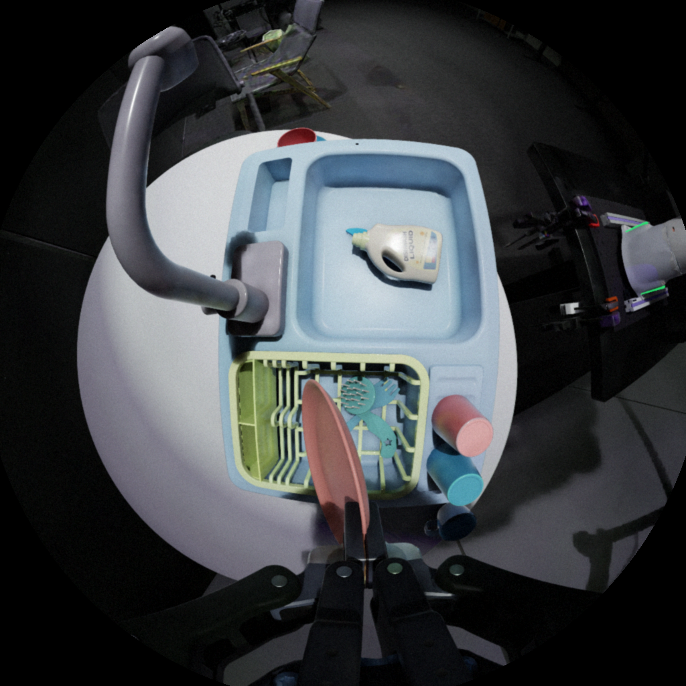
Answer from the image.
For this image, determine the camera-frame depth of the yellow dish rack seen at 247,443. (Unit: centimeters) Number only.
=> 23.1
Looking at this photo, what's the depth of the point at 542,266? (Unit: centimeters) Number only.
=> 126.1
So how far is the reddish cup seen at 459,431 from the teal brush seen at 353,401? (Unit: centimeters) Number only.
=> 12.5
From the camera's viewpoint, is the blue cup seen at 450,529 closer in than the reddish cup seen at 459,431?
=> no
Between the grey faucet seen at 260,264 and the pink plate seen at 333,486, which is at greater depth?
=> grey faucet
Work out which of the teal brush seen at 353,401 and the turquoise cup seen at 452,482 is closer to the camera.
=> turquoise cup
